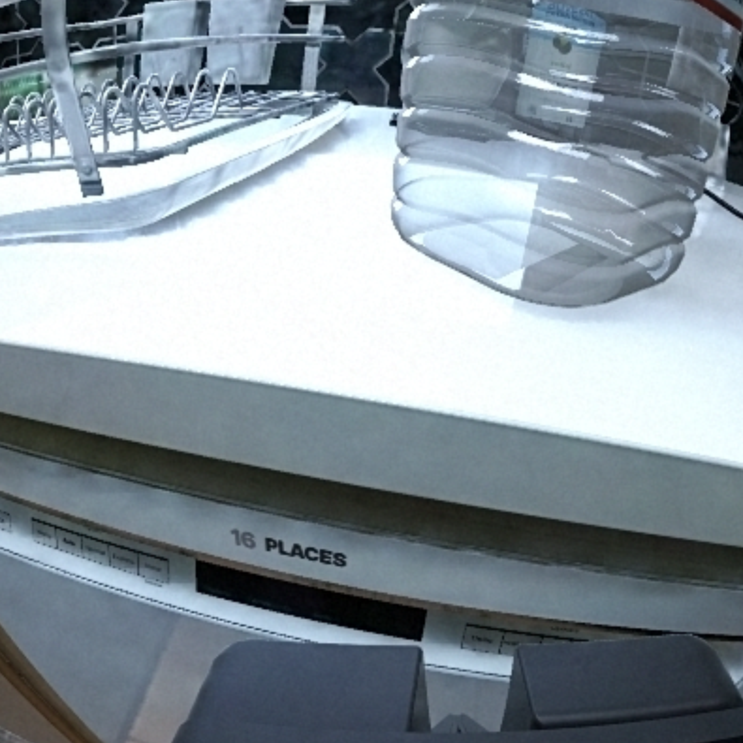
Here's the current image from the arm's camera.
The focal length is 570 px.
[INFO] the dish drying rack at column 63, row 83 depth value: 19.1 cm.
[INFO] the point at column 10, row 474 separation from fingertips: 24.6 cm.
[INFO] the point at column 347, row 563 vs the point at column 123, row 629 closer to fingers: The point at column 347, row 563.
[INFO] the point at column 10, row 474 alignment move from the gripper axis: 22.3 cm left, then 3.0 cm up.
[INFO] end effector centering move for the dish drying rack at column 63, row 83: 18.7 cm left, then 21.8 cm up.
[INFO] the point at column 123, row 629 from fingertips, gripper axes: 21.1 cm left, then 9.8 cm down, then 13.9 cm forward.
